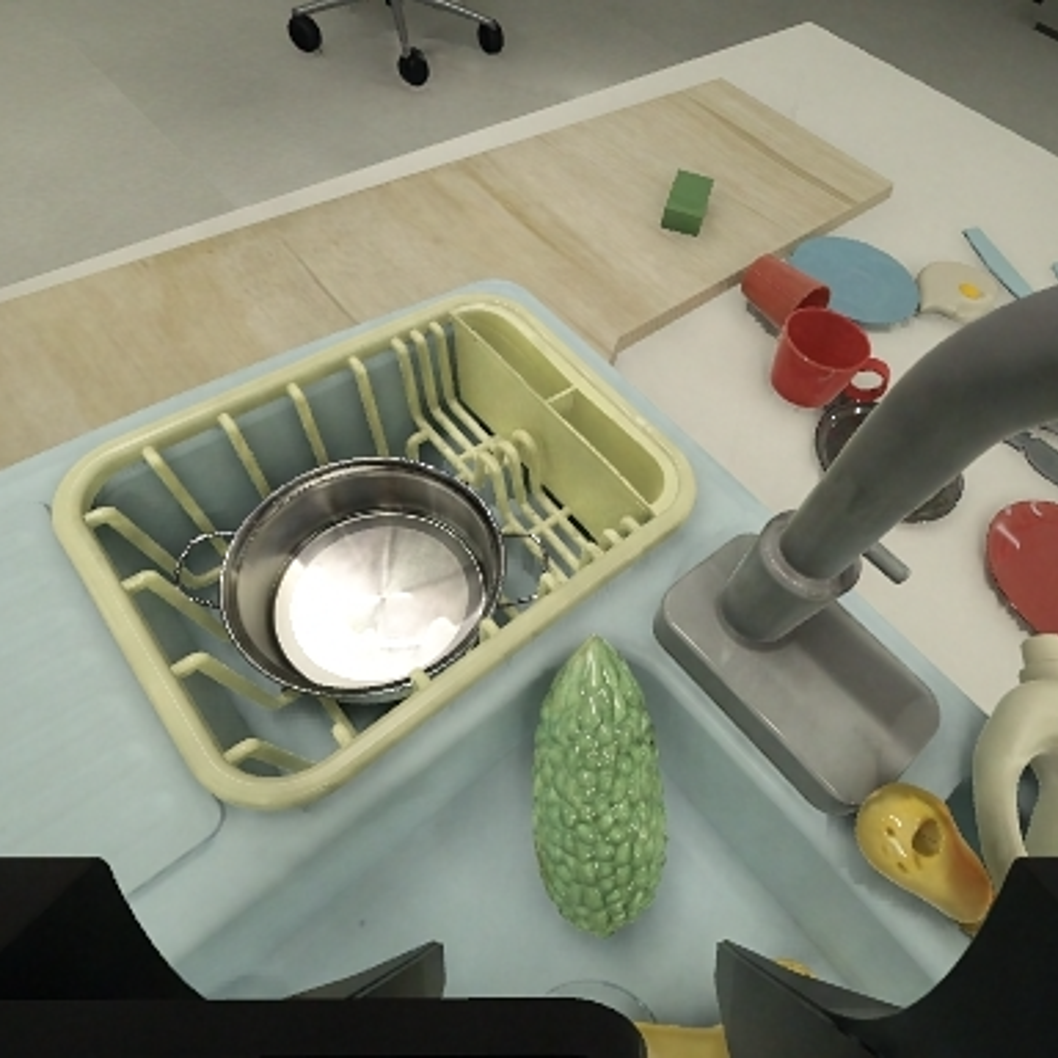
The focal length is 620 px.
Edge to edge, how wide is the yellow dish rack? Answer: 18.2 centimetres
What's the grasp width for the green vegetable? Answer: 4.0 centimetres
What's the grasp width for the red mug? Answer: 6.7 centimetres
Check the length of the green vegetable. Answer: 9.1 centimetres
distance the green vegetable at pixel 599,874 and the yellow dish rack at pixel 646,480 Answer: 13.9 centimetres
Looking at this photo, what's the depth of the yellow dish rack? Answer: 24.8 centimetres
